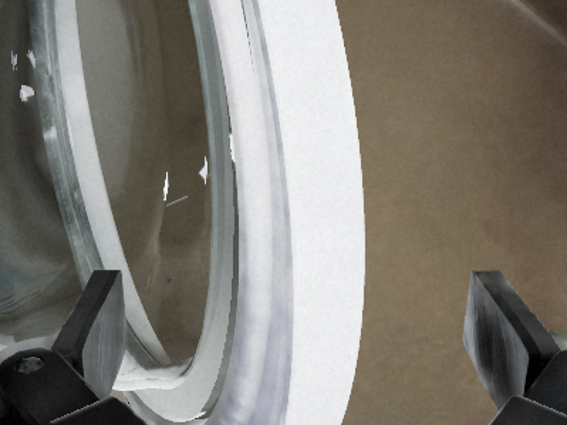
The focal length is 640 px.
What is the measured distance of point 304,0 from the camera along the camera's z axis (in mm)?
245

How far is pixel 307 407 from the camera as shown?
11.22 inches

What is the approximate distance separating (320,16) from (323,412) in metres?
0.175

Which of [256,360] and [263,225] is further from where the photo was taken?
[256,360]

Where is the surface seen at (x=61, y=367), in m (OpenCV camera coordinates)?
(-0.039, 0.027, 0.111)

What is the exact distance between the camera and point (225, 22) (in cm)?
24.2

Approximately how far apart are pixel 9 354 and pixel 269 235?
142 mm

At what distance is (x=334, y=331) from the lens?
0.897 ft

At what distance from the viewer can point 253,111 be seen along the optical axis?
0.802 ft

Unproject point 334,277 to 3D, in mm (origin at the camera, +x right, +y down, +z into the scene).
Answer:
(21, 27, 263)

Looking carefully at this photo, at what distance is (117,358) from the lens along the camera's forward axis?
148 mm

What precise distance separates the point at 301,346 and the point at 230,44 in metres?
0.124

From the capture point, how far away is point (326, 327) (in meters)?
0.269

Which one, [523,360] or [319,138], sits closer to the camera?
[523,360]

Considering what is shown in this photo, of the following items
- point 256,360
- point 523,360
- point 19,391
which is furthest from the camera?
point 256,360

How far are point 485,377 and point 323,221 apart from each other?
0.382 feet

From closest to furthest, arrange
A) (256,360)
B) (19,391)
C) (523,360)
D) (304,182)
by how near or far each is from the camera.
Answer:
1. (19,391)
2. (523,360)
3. (304,182)
4. (256,360)

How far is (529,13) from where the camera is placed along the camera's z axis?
1.568 meters

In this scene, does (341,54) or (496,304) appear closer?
(496,304)

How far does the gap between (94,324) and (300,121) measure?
5.24 inches

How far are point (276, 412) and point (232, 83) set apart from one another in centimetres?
14.6

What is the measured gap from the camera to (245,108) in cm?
24.5

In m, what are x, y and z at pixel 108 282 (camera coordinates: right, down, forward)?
(-0.040, 0.016, 0.147)
